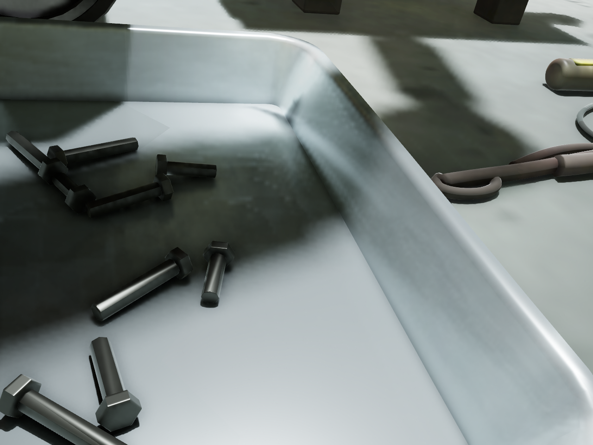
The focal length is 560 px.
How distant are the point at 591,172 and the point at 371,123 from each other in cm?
14.8

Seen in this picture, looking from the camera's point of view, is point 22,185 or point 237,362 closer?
point 237,362

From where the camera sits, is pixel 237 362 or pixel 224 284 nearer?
pixel 237 362

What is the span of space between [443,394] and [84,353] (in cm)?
10.5

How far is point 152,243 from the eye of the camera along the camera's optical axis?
20.1 centimetres

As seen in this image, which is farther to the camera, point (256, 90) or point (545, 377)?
point (256, 90)

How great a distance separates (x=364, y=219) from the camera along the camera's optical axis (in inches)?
8.64

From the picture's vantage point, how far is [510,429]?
0.143 m

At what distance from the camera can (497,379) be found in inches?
5.91

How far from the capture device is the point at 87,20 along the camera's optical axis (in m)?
0.325

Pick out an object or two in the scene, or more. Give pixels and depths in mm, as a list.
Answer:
- bolt (105, 366): 148 mm
- screwdriver (573, 77): 403 mm

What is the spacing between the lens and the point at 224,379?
0.520 feet

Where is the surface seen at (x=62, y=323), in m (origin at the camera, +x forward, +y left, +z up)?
(0.166, 0.070, -0.030)

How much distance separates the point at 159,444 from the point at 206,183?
4.82 inches

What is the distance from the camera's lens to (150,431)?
0.142m

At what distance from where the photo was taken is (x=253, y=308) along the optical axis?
0.183 metres

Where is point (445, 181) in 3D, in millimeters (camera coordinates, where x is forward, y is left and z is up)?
(262, -71, 19)

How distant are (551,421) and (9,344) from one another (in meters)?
0.145
